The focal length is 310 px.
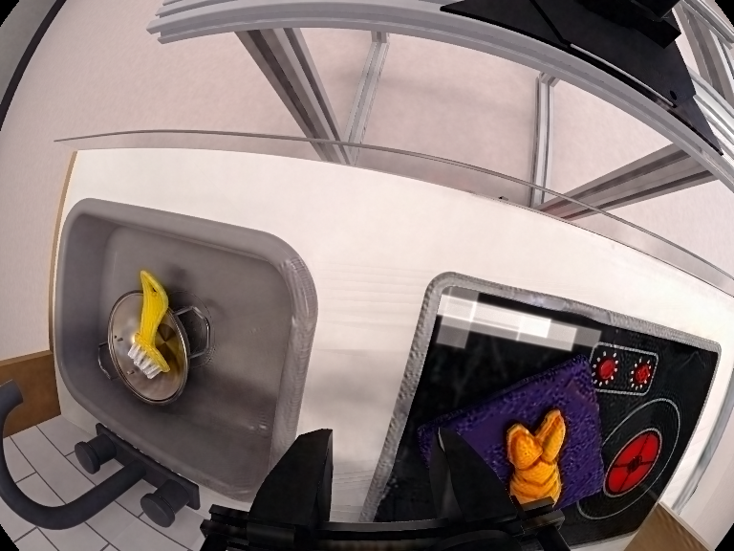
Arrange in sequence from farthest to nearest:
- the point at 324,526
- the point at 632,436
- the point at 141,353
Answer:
the point at 141,353 → the point at 632,436 → the point at 324,526

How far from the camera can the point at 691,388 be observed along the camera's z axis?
127 millimetres

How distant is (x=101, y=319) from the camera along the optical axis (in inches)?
8.60

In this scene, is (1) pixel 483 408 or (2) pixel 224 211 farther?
(2) pixel 224 211

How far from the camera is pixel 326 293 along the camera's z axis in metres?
0.153

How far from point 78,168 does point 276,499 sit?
297mm

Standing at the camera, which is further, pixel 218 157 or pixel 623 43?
pixel 218 157

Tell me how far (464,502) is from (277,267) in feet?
0.422

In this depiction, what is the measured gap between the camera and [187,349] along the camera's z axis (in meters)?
0.196

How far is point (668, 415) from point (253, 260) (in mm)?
333

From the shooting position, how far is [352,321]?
0.499 feet

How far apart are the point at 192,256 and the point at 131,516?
21.9cm

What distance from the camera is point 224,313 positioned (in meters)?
0.215

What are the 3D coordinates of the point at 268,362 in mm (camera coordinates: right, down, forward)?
(-73, 64, 213)

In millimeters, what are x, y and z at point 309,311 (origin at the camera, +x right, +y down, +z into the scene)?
(-28, 18, 147)

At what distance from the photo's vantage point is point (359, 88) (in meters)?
0.638

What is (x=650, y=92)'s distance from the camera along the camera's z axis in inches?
3.23
